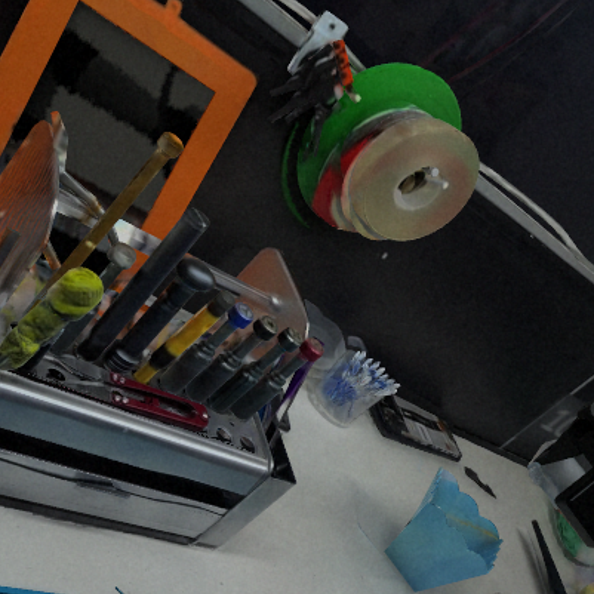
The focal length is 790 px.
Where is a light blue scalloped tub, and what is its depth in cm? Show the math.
Location: (452, 517)
Edge pixels: (400, 572), (478, 508)
Size in pixels = √((478 - 400)² + (572 - 508)²) = 101 px
Real size ≈ 9.9 cm
Distance = focal length × real size / size in pixels = 790 × 9.9 / 101 = 77.4 cm
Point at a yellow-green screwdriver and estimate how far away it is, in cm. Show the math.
Location: (34, 345)
Edge pixels: (33, 308), (60, 334)
Size in pixels = √((60 - 33)² + (334 - 308)²) = 37 px
Real size ≈ 1.8 cm
Distance = focal length × real size / size in pixels = 790 × 1.8 / 37 = 38.4 cm
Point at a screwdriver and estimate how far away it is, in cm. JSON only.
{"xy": [286, 338], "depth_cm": 47.2}
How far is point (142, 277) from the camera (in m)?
0.421
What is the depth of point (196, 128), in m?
0.614
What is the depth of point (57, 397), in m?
0.421
